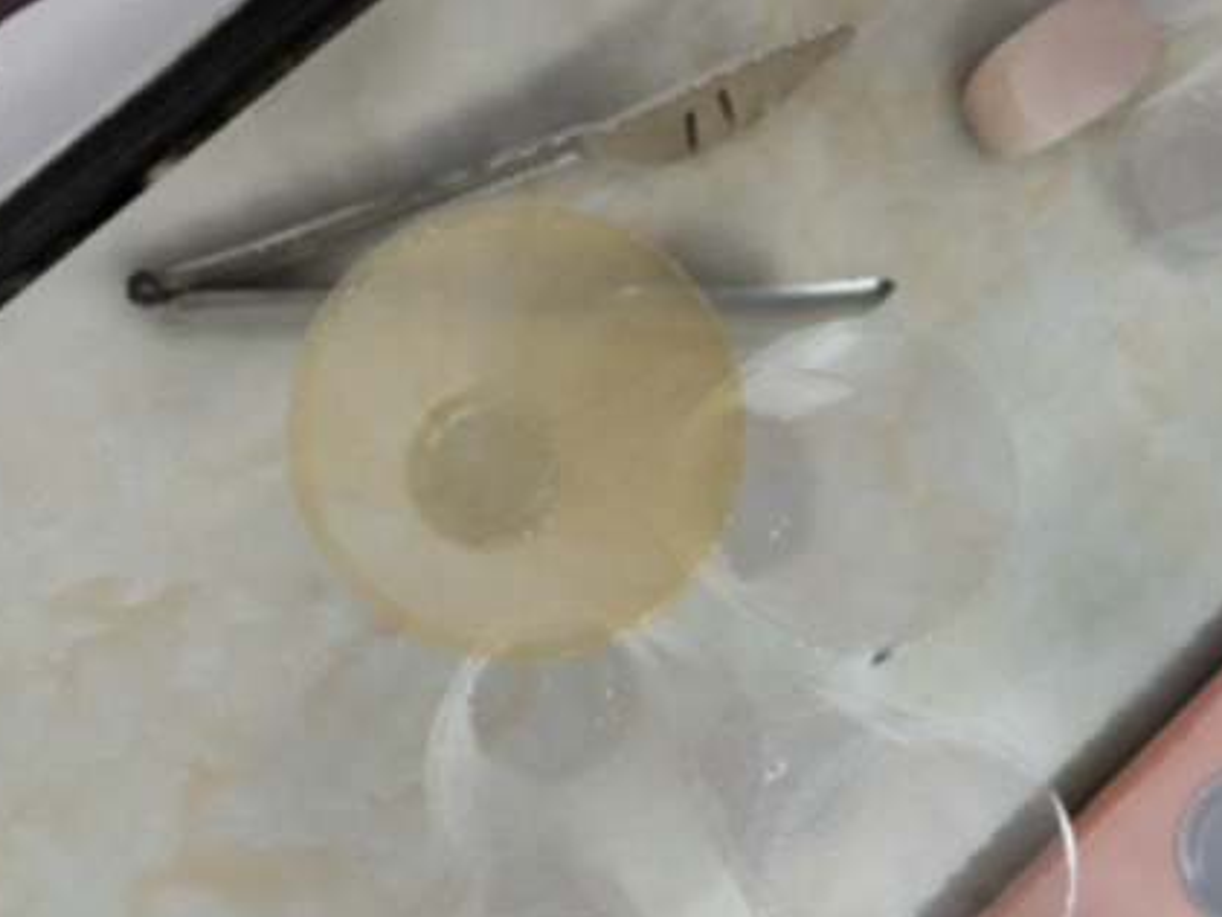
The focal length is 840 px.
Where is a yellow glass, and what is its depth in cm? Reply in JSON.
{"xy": [451, 396], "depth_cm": 27.5}
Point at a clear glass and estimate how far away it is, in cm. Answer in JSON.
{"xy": [898, 860], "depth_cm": 26.7}
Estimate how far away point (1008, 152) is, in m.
0.301
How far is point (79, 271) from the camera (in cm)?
28.0
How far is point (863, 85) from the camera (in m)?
0.302
